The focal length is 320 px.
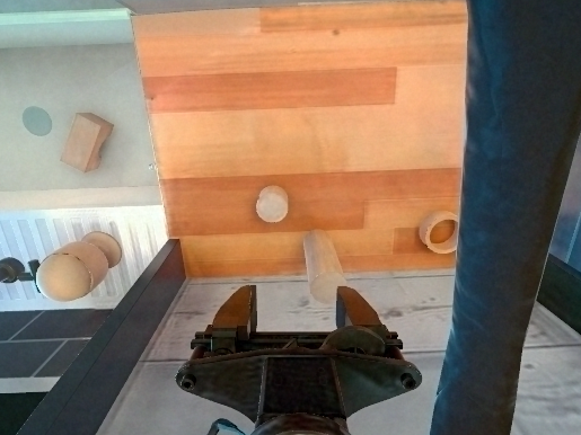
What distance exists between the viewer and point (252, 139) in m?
0.294

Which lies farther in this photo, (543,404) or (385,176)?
(385,176)

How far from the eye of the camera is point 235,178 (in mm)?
306

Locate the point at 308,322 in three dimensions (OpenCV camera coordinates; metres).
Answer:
(0.015, 0.088, 0.263)

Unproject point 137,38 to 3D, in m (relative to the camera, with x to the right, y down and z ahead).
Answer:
(-0.129, -0.150, 0.267)

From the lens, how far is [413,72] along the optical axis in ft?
0.914

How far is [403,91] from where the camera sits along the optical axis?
0.283m

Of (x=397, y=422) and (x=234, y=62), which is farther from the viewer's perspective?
(x=234, y=62)

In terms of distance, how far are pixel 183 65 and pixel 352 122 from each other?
0.513 feet

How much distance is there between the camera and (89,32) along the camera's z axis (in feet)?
0.979

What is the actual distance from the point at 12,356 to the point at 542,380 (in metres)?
0.416

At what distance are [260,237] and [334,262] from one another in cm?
9.7

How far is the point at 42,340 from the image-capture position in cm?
30.0

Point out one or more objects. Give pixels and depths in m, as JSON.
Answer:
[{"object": "wooden bridge block", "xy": [85, 135], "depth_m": 0.351}, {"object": "short wooden cylinder", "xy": [274, 211], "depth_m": 0.286}, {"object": "wooden ring", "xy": [452, 241], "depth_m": 0.321}, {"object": "wooden cup", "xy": [107, 251], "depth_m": 0.315}, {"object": "tall wooden cylinder", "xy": [323, 283], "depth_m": 0.242}]

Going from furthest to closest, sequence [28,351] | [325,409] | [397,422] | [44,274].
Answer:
[28,351] → [44,274] → [397,422] → [325,409]

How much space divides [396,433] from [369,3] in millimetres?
306

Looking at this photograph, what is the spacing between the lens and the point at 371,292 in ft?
0.993

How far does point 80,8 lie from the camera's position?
72.0 cm
